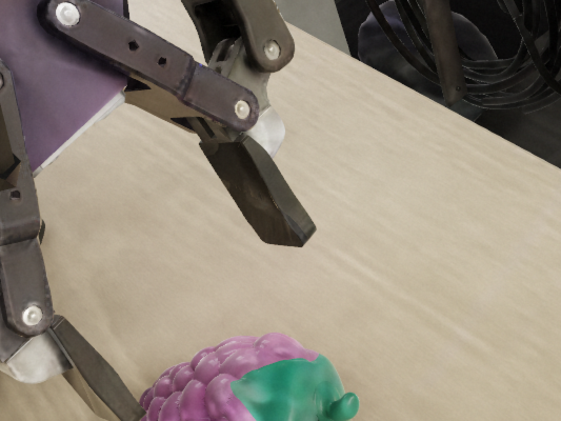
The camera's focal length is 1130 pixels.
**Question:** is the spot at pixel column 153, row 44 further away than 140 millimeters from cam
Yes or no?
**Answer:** Yes

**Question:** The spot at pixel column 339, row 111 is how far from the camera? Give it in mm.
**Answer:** 468 millimeters

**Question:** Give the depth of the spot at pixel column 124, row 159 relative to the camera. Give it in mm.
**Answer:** 490 millimeters

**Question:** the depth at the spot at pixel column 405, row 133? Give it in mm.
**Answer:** 445 millimeters

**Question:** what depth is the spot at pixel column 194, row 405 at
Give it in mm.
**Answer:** 324 millimeters

